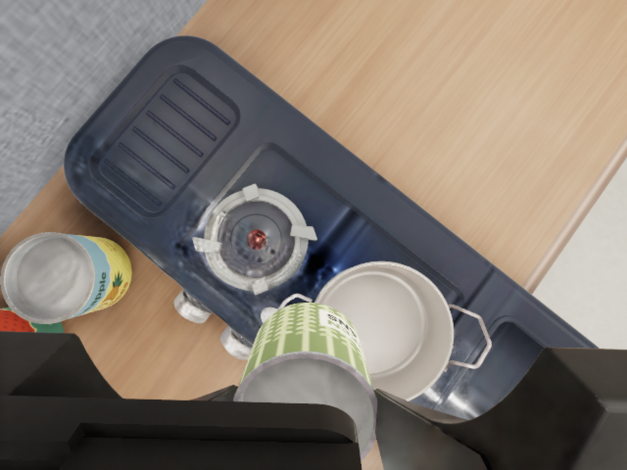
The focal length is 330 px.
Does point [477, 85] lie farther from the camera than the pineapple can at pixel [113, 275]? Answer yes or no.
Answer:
yes
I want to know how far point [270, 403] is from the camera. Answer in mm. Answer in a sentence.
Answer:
The distance from the camera to point [270, 403] is 37 millimetres.
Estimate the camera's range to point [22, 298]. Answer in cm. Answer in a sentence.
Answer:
The distance between the lens and point [22, 298] is 23.7 centimetres.
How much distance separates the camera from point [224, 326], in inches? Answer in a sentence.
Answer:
The z-distance from the camera to point [224, 326] is 11.1 inches.
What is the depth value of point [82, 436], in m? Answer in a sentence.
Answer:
Relative to the camera, point [82, 436] sits at a depth of 0.034 metres.
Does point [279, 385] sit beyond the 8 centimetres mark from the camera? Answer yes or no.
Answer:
yes
